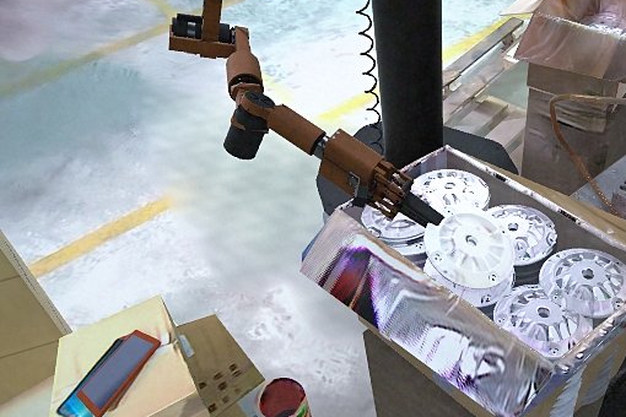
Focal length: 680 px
Work out how long the phone seen at 103,390 is. Give it in mm. 159
Which is farther out, the orange-brown hose seen at 597,99 or the lined cardboard box seen at 527,382? orange-brown hose
What distance is the white spoked disc seen at 606,282 from the camera at? Give it in mm. 1004
